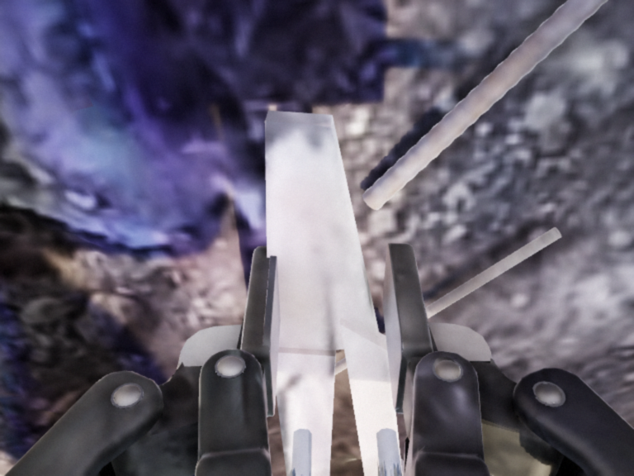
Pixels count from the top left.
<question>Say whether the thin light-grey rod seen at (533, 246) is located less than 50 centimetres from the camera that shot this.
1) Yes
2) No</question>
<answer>1</answer>
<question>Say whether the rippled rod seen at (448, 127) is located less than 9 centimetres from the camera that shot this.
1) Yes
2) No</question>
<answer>2</answer>
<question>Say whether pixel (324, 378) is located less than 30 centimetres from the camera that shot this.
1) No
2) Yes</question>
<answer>2</answer>
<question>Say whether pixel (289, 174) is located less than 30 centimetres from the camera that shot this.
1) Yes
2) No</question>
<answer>1</answer>
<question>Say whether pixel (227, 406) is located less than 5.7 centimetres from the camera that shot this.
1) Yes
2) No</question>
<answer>2</answer>
